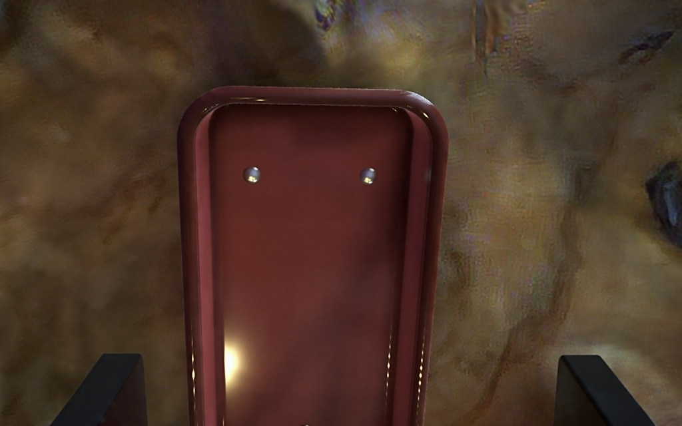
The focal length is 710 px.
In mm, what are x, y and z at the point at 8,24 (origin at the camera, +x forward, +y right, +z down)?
(141, -66, -37)

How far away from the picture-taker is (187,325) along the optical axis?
141 millimetres

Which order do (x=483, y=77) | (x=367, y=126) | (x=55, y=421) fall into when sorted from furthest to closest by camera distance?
(x=483, y=77) → (x=367, y=126) → (x=55, y=421)

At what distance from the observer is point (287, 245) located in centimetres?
15.4

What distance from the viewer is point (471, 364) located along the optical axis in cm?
19.2

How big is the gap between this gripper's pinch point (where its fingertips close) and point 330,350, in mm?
25

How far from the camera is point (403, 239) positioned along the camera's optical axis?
0.15m

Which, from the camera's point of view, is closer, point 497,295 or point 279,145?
point 279,145

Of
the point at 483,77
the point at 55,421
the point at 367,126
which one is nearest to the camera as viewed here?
the point at 55,421

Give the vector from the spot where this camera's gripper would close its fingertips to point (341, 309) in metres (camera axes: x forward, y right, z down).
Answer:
(0.021, -0.002, -0.011)

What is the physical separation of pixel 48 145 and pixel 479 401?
0.417 ft

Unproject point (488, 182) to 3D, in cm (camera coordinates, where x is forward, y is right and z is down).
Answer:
(18.0, 3.8, -0.8)

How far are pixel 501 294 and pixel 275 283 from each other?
0.214ft

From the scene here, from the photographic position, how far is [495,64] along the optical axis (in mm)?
169

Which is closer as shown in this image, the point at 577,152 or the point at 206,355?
the point at 206,355

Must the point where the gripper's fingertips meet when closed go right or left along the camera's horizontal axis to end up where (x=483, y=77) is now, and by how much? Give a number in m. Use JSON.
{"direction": "right", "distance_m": 0.033}

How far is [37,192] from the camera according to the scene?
0.546 ft

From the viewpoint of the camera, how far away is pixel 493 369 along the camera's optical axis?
0.625ft

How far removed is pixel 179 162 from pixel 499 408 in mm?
112

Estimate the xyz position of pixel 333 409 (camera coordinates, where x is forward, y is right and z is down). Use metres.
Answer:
(0.170, -0.002, 0.047)

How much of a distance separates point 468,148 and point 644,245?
50mm

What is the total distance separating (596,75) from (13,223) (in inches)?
5.58

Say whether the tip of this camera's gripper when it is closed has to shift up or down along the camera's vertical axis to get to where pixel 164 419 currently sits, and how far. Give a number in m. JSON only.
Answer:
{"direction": "down", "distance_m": 0.024}

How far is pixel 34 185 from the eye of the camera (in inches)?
6.49

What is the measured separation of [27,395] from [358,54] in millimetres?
125

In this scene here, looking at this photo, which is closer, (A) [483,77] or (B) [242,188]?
(B) [242,188]

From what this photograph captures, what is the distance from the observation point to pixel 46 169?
0.536ft
